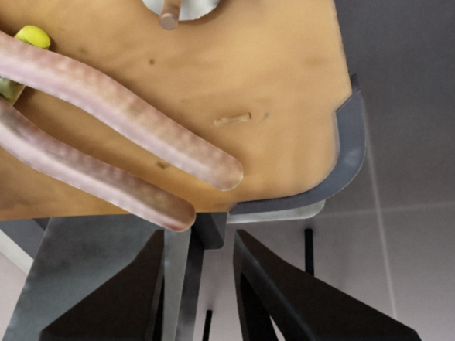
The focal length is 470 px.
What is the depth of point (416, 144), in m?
0.87
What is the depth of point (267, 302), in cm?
11.2
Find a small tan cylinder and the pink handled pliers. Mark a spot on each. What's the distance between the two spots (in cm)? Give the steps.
Small tan cylinder: pixel (227, 121), depth ≈ 20.5 cm
Pink handled pliers: pixel (16, 61), depth ≈ 17.1 cm
Offset across the image ≈ 8.4 cm
Depth offset = 20.5 - 17.1 = 3.4 cm
Straight-line distance = √(offset across the image² + depth offset²) = √(8.4² + 3.4²) = 9.1 cm
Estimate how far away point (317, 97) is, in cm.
19.2
